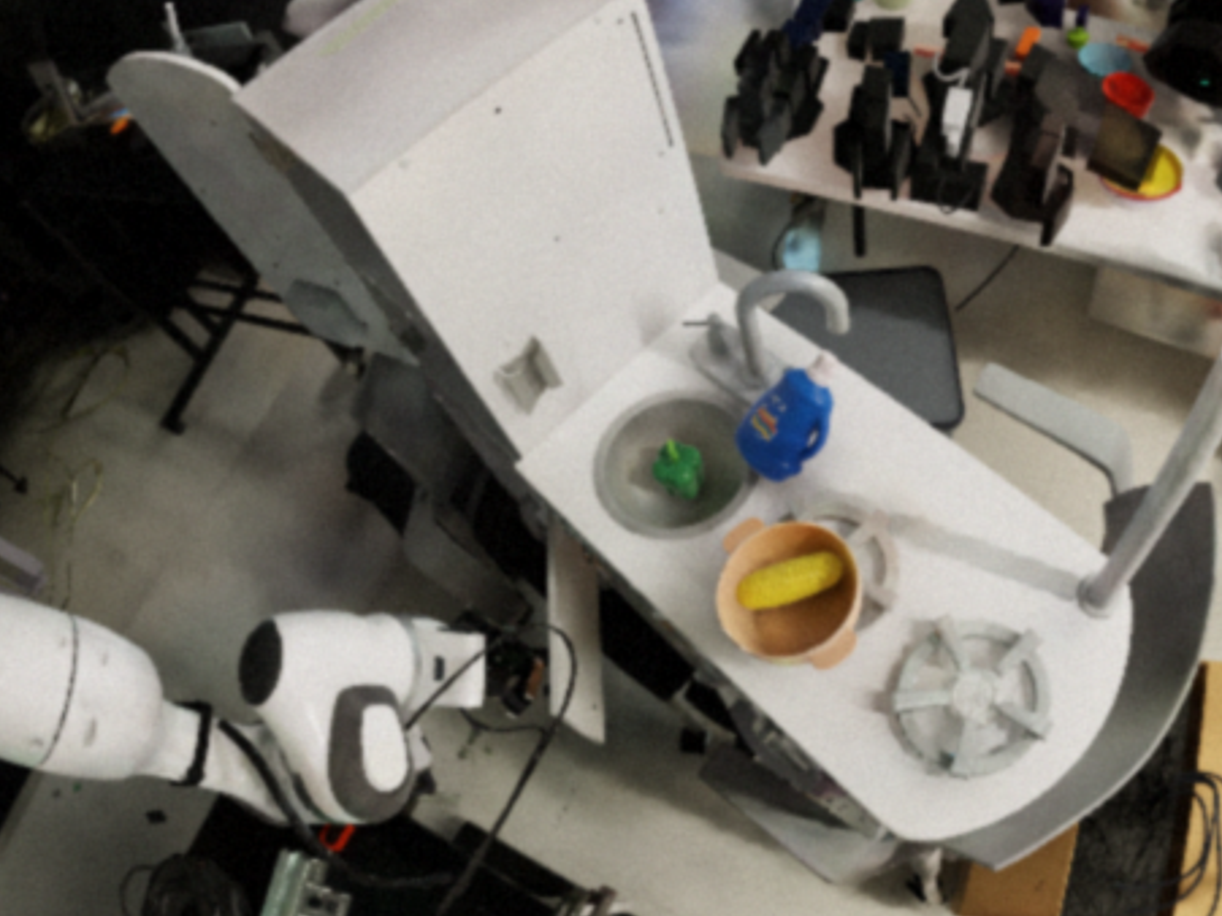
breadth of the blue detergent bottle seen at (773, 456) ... 98 mm.
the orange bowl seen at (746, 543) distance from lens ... 723 mm.
